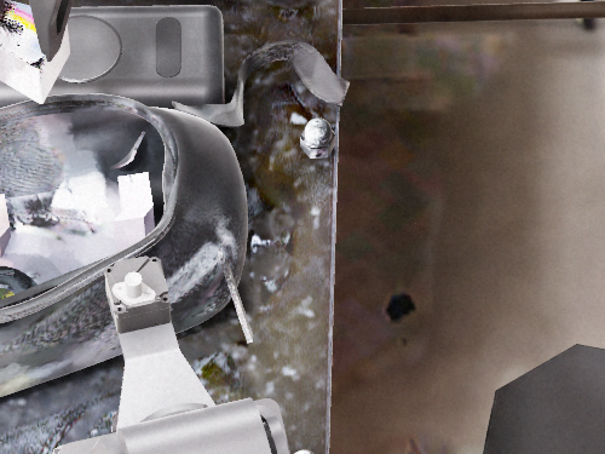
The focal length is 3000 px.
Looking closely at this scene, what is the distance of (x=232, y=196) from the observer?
65.24 inches

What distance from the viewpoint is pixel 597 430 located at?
101.76 inches

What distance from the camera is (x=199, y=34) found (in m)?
1.763

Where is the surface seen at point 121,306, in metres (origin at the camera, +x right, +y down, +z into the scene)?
(-0.081, 0.036, 1.335)

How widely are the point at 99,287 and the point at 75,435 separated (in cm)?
10.1

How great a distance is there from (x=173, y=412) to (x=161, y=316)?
0.216 ft

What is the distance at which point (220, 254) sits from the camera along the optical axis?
1.648 metres

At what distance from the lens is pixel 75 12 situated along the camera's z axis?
69.76 inches

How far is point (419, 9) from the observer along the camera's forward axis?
2.780 meters

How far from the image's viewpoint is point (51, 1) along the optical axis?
5.058ft

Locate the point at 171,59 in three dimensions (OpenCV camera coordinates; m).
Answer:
(-0.077, -0.098, 1.752)

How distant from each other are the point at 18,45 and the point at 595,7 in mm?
1268

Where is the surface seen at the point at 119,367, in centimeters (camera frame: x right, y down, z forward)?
(-10.3, 7.9, 169.0)

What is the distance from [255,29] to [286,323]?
8.21 inches

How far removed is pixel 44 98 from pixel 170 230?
0.323 ft

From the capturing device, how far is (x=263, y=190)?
1.756 metres

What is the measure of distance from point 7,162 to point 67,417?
15.1 cm

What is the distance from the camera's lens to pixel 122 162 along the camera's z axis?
1722mm
